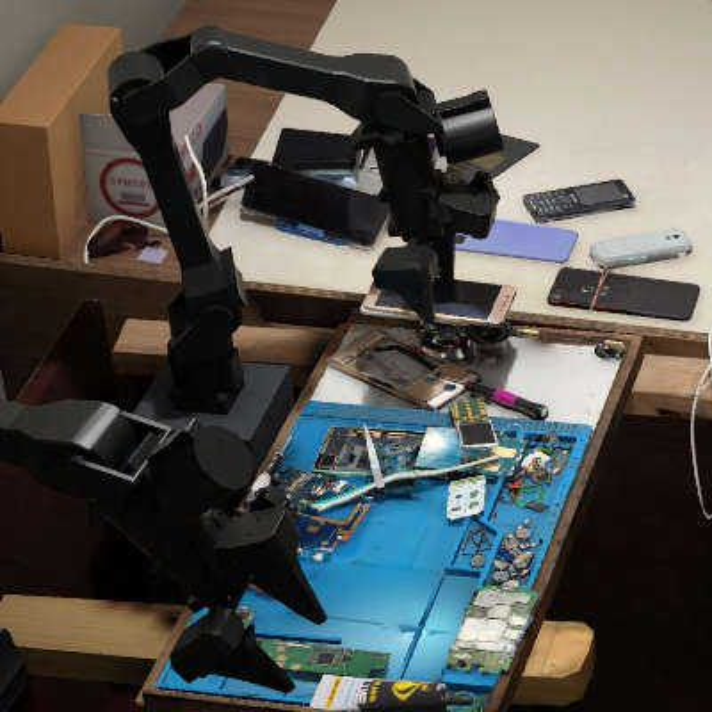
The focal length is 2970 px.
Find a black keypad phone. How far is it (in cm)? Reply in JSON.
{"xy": [574, 209], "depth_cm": 344.0}
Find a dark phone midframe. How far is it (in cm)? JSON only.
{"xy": [346, 449], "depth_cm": 307.1}
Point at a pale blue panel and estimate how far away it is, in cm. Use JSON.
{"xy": [445, 438], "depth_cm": 306.6}
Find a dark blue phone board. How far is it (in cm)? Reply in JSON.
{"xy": [303, 486], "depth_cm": 302.1}
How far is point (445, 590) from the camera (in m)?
2.878
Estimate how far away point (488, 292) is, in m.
3.151
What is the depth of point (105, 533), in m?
3.308
